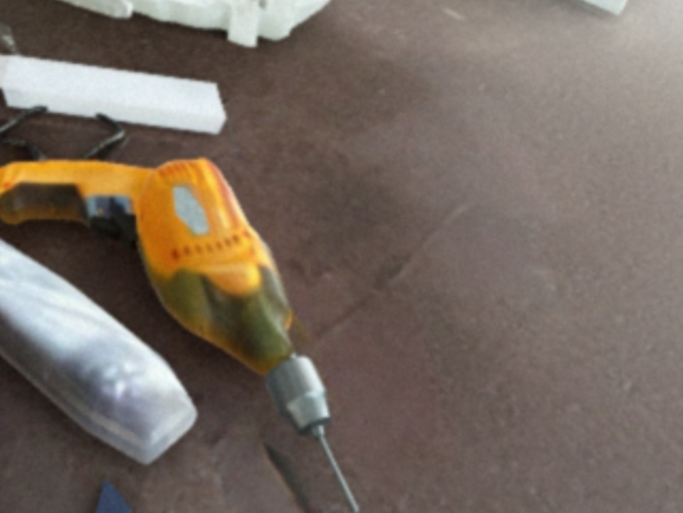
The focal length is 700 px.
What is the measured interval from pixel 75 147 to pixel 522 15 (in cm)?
71.5

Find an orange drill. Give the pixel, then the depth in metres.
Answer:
[160,216], 0.563 metres

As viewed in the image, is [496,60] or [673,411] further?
[496,60]

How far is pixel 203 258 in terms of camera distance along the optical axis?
0.539m

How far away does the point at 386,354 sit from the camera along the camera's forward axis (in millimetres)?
607

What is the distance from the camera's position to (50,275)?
526mm

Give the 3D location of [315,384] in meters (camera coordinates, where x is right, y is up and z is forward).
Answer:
(-0.020, -0.091, 0.507)

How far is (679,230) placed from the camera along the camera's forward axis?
817 millimetres

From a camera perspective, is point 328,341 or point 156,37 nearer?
point 328,341

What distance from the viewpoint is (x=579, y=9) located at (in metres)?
1.137

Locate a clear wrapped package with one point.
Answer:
(86, 337)

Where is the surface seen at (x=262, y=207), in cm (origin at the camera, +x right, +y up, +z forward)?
(-8.0, 4.9, 68.7)

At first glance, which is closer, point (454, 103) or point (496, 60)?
point (454, 103)

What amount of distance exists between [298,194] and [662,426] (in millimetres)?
378

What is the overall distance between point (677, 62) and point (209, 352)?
865mm

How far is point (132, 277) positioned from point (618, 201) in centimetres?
54.5

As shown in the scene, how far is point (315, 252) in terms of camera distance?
665 millimetres

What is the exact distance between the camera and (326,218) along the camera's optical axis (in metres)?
0.699

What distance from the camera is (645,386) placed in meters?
0.656
